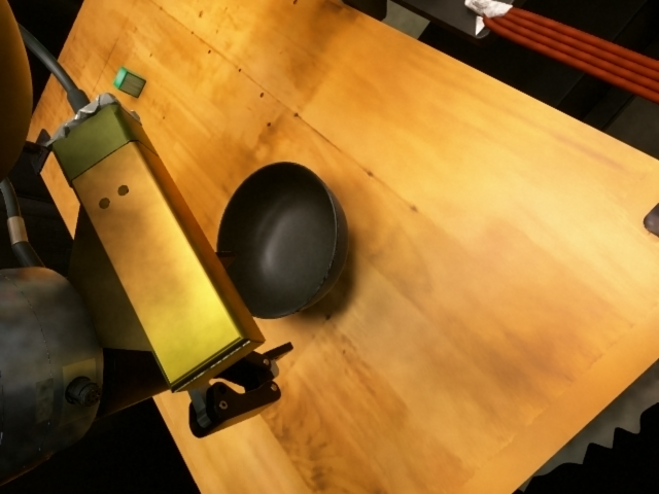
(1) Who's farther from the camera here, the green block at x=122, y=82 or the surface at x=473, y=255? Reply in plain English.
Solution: Probably the green block at x=122, y=82.
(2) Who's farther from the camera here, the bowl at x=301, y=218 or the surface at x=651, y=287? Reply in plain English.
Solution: Probably the bowl at x=301, y=218.
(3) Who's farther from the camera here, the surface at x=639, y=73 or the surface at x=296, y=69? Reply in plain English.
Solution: Probably the surface at x=296, y=69.
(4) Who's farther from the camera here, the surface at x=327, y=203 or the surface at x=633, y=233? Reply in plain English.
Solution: Probably the surface at x=327, y=203.
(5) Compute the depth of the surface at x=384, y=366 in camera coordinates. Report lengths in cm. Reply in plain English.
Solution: Maybe 44 centimeters.
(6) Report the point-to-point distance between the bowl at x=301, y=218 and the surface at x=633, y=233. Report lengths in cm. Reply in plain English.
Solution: 33 centimeters or so.
